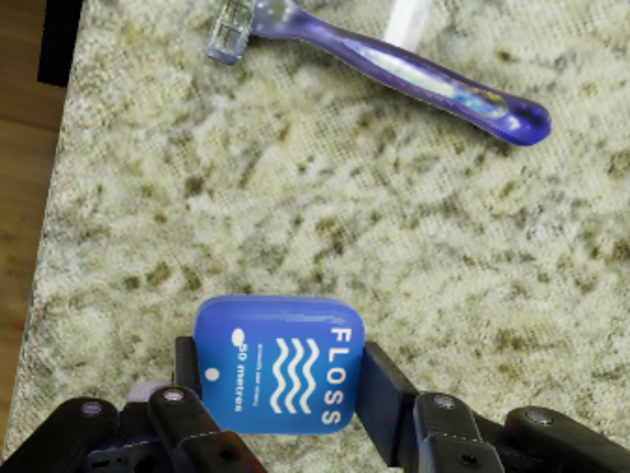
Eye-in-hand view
1. What depth does the camera see the purple-blue razor at column 391, row 70 at?
around 18.6 centimetres
2. Please report the distance between the lens and the blue dental floss container at column 292, row 391.
around 16.0 centimetres
3. Is the spot at pixel column 156, row 434 more in the foreground than the spot at pixel column 236, row 425? True or false?
true
4. What's the range from the camera to the spot at pixel column 354, row 335?
around 16.3 centimetres
